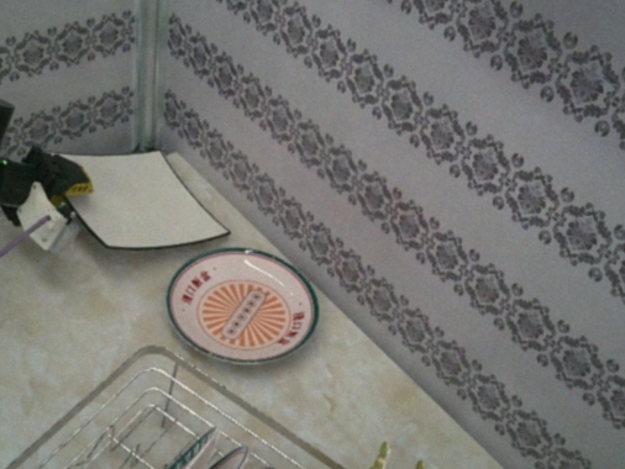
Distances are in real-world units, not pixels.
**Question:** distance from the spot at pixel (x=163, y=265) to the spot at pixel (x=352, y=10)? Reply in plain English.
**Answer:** It's about 0.45 m.

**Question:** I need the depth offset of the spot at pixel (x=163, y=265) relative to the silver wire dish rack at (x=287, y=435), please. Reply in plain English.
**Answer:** 0.28 m farther.

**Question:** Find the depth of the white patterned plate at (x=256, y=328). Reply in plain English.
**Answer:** It's 1.01 m away.

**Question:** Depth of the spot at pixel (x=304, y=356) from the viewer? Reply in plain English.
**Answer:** Roughly 1.01 m from the viewpoint.

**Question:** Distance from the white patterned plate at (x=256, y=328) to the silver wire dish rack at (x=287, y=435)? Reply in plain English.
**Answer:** Around 0.23 m, point to point.

